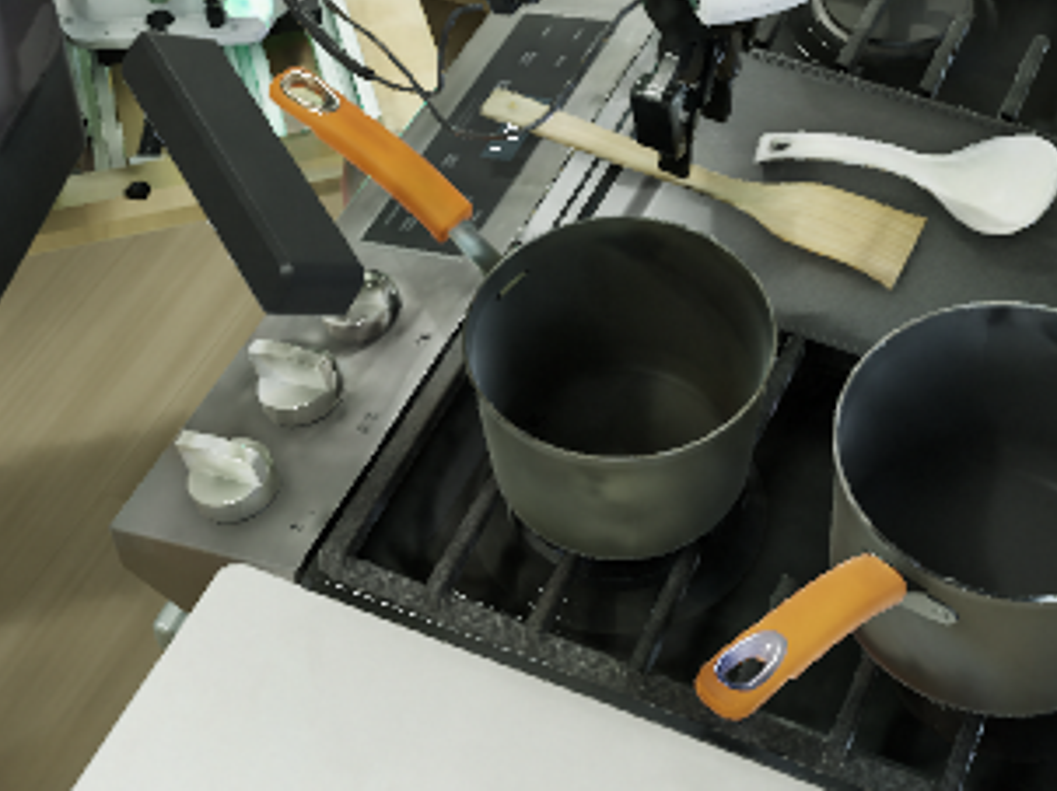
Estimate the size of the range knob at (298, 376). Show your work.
Physical span ≈ 4.8 cm
Edges: (292, 346), (309, 423)
Span in pixels = sqrt((309 - 292)^2 + (423 - 346)^2) = 79 px
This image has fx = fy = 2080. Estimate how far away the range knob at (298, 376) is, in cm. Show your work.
Distance = focal length * physical span / span in pixels = 2080 * 4.8 / 79 = 126.4 cm
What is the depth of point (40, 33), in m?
1.554
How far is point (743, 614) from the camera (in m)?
1.191
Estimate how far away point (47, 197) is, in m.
1.563
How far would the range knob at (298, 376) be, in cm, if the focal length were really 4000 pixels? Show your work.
Distance = focal length * physical span / span in pixels = 4000 * 4.8 / 79 = 243.0 cm
